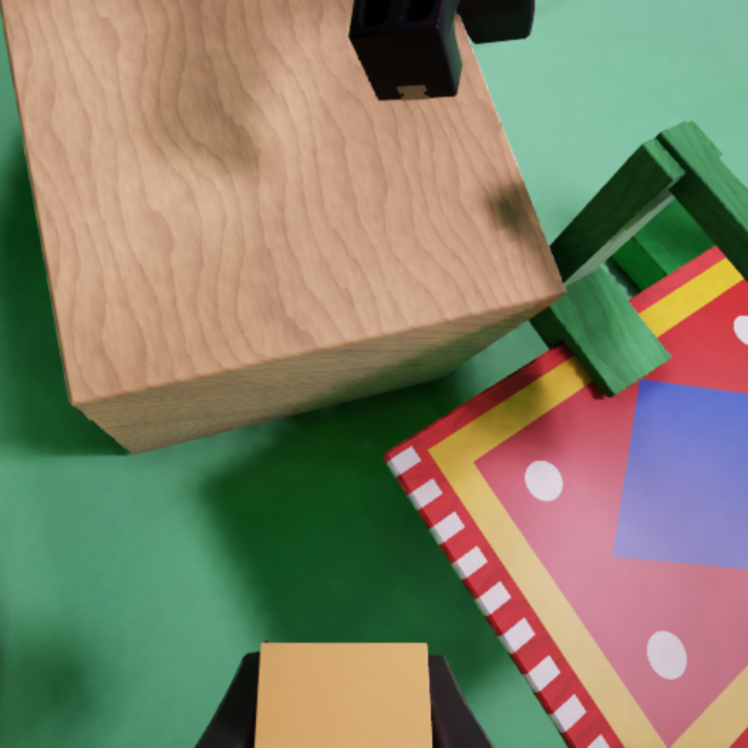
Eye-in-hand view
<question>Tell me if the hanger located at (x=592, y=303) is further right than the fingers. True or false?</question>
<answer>True.</answer>
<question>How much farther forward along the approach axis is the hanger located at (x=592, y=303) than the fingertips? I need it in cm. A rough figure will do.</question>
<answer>10 centimeters.</answer>
